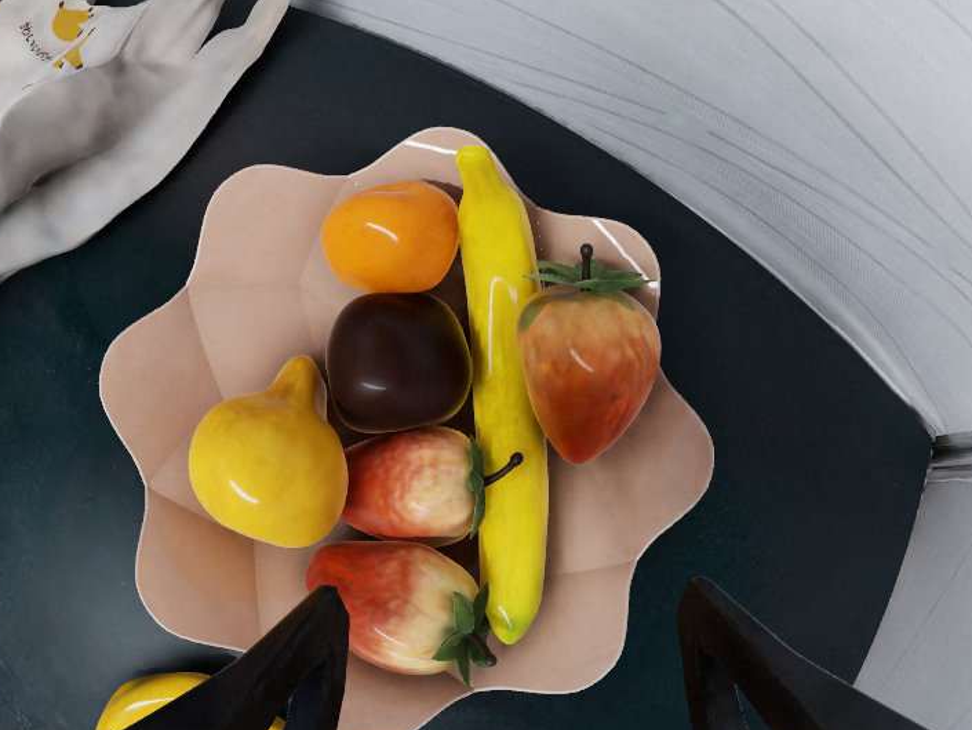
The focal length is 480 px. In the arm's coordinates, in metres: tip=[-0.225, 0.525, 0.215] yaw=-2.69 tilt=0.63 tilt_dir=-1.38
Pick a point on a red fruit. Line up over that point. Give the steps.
Red fruit: pixel (418, 624)
Going straight down, the gripper lands at: (464, 533)
Error right in the image: about -0.022 m
Error up in the image: about -0.024 m
Image right, in the arm's axes = (cos(yaw), sin(yaw)) = (cos(-2.69), sin(-2.69)) = (-0.900, -0.436)
Image up, in the arm's axes = (-sin(yaw), cos(yaw)) = (0.436, -0.900)
Move = error right * image right + error up * image up = -0.022 * (-0.900, -0.436) + (-0.024) * (0.436, -0.900) = (0.009, 0.031) m
New position = tip + move = (-0.225, 0.525) + (0.009, 0.031) = (-0.216, 0.556) m
Length of the move = sqrt(0.009^2 + 0.031^2) = 0.032 m
Lined up before moving (within 0.02 m)? 0.032 >= 0.02, so no
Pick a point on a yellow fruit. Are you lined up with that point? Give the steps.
Yellow fruit: pixel (265, 479)
Going straight down, the gripper lands at: (464, 533)
Error right in the image: about -0.071 m
Error up in the image: about 0.026 m
Image right, in the arm's axes = (cos(yaw), sin(yaw)) = (cos(-2.69), sin(-2.69)) = (-0.900, -0.436)
Image up, in the arm's axes = (-sin(yaw), cos(yaw)) = (0.436, -0.900)
Move = error right * image right + error up * image up = -0.071 * (-0.900, -0.436) + 0.026 * (0.436, -0.900) = (0.075, 0.008) m
New position = tip + move = (-0.225, 0.525) + (0.075, 0.008) = (-0.150, 0.533) m
Length of the move = sqrt(0.075^2 + 0.008^2) = 0.075 m
Lined up (within 0.02 m)? 0.075 >= 0.02, so no
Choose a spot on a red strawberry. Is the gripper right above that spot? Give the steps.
Red strawberry: pixel (612, 377)
Going straight down, the gripper lands at: (464, 533)
Error right in the image: about 0.045 m
Error up in the image: about 0.060 m
Image right, in the arm's axes = (cos(yaw), sin(yaw)) = (cos(-2.69), sin(-2.69)) = (-0.900, -0.436)
Image up, in the arm's axes = (-sin(yaw), cos(yaw)) = (0.436, -0.900)
Move = error right * image right + error up * image up = 0.045 * (-0.900, -0.436) + 0.060 * (0.436, -0.900) = (-0.014, -0.074) m
New position = tip + move = (-0.225, 0.525) + (-0.014, -0.074) = (-0.239, 0.451) m
Length of the move = sqrt((-0.014)^2 + (-0.074)^2) = 0.075 m
Lined up (within 0.02 m)? 0.075 >= 0.02, so no
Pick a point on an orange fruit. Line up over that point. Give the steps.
Orange fruit: pixel (415, 233)
Going straight down, the gripper lands at: (464, 533)
Error right in the image: about -0.023 m
Error up in the image: about 0.115 m
Image right, in the arm's axes = (cos(yaw), sin(yaw)) = (cos(-2.69), sin(-2.69)) = (-0.900, -0.436)
Image up, in the arm's axes = (-sin(yaw), cos(yaw)) = (0.436, -0.900)
Move = error right * image right + error up * image up = -0.023 * (-0.900, -0.436) + 0.115 * (0.436, -0.900) = (0.071, -0.093) m
New position = tip + move = (-0.225, 0.525) + (0.071, -0.093) = (-0.154, 0.432) m
Length of the move = sqrt(0.071^2 + (-0.093)^2) = 0.117 m
Lined up before moving (within 0.02 m)? 0.117 >= 0.02, so no
